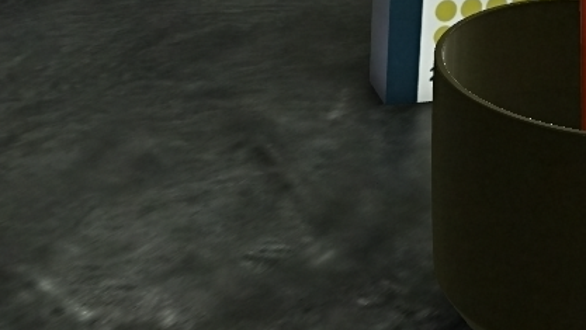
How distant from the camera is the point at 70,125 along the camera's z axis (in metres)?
0.534

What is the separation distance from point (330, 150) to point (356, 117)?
0.035 m

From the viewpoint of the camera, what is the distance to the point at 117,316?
1.328ft

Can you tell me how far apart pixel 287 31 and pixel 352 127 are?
4.54 inches

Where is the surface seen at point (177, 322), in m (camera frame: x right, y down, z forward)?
(-0.039, 0.053, 0.402)

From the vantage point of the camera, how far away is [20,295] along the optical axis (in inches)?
16.37

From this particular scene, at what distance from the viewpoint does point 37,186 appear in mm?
485

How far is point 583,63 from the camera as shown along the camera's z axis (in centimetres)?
39.7

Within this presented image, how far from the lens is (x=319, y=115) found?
0.541 meters

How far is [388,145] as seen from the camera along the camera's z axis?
516 millimetres

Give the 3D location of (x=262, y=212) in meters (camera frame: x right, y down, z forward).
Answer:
(-0.012, 0.019, 0.466)

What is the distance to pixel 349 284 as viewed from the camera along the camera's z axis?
0.422 meters

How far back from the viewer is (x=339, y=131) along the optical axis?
0.528m

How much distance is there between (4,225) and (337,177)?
0.441ft

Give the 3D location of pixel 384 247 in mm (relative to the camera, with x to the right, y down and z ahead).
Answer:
(34, 31, 443)
